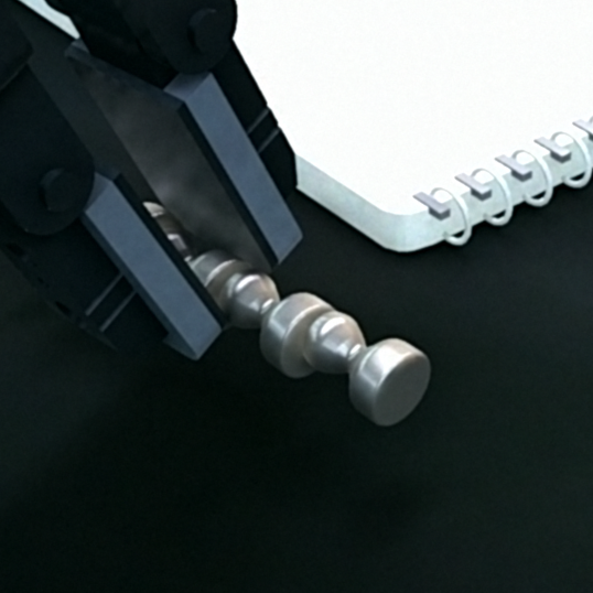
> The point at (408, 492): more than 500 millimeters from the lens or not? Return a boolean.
false
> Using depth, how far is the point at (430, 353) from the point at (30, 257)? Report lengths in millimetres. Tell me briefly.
Around 68 millimeters.
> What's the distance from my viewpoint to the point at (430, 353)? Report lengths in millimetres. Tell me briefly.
272 millimeters.
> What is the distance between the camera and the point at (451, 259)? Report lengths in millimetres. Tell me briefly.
I'd estimate 291 millimeters.
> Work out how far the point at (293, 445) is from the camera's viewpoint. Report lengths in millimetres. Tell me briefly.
Roughly 257 millimeters.
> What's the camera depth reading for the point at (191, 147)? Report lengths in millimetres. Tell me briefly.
236 millimeters or so.
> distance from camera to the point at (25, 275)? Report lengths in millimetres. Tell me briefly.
244 millimeters, roughly.
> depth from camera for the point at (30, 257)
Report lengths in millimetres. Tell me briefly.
The depth is 231 millimeters.
